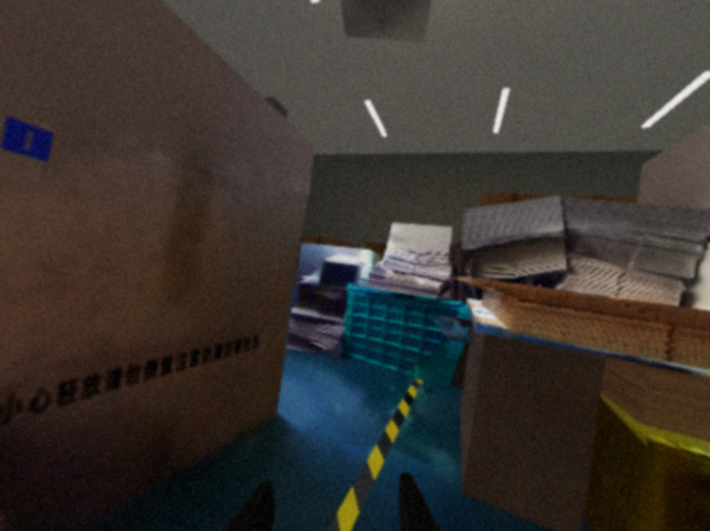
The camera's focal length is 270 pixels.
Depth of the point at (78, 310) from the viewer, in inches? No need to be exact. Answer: Looks like 17 inches.
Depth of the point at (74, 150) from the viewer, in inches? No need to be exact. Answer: Looks like 15 inches.
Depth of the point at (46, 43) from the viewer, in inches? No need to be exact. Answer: Looks like 13 inches.
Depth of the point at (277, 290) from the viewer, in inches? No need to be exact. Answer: Looks like 32 inches.
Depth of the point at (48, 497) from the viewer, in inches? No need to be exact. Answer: Looks like 17 inches.
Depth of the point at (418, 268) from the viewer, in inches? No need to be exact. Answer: Looks like 55 inches.
